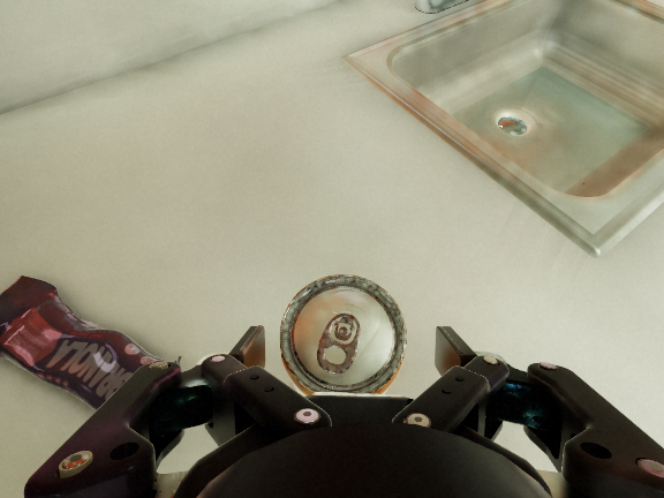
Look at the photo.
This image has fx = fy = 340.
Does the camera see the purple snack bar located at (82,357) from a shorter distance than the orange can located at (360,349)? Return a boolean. false
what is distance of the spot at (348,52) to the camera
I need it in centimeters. 44
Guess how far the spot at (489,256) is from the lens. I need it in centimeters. 28
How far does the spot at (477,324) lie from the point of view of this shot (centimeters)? 25
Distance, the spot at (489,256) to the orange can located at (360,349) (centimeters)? 19
